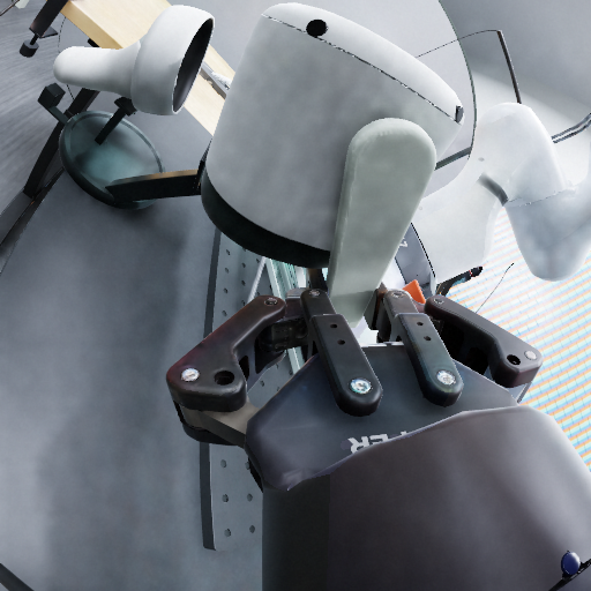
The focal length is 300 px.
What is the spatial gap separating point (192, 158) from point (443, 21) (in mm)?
1231

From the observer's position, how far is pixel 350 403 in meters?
0.068

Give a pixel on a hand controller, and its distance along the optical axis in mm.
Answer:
[167, 42], 123 mm

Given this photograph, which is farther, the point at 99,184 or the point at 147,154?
the point at 147,154

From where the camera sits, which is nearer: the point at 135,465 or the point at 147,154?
the point at 135,465

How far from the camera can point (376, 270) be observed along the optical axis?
0.407 feet

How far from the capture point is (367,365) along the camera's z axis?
0.259 feet

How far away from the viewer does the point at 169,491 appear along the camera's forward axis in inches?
5.67

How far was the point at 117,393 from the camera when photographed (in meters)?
0.148

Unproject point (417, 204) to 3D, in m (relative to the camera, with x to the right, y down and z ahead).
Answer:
(0.042, -0.031, 0.094)

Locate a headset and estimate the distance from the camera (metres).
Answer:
(305,112), 0.077 metres

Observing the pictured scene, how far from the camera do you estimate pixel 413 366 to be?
0.277 feet

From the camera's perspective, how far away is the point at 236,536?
153 mm

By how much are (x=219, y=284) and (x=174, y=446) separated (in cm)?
14.9

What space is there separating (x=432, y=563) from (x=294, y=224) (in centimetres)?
10.5

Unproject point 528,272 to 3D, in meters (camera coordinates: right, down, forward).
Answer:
(0.973, -0.094, 0.976)

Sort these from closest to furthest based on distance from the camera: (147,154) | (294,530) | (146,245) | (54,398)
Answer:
(294,530) < (54,398) < (146,245) < (147,154)

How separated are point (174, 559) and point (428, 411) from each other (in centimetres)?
17.3

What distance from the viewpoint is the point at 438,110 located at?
74 mm
